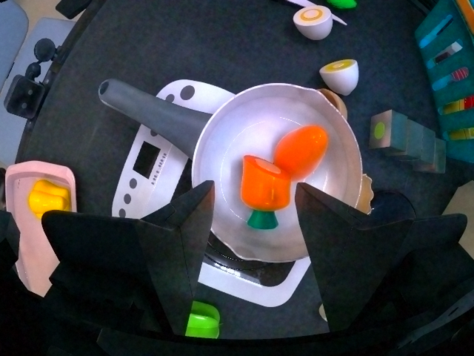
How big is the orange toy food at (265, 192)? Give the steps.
Actual size ≈ 4.6 cm
Opposite edges: (262, 229), (268, 161)
Size in pixels = sqrt((268 - 262)^2 + (229 - 161)^2) = 68 px
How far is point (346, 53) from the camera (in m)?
0.198
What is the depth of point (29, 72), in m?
0.163
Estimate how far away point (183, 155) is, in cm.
16.8
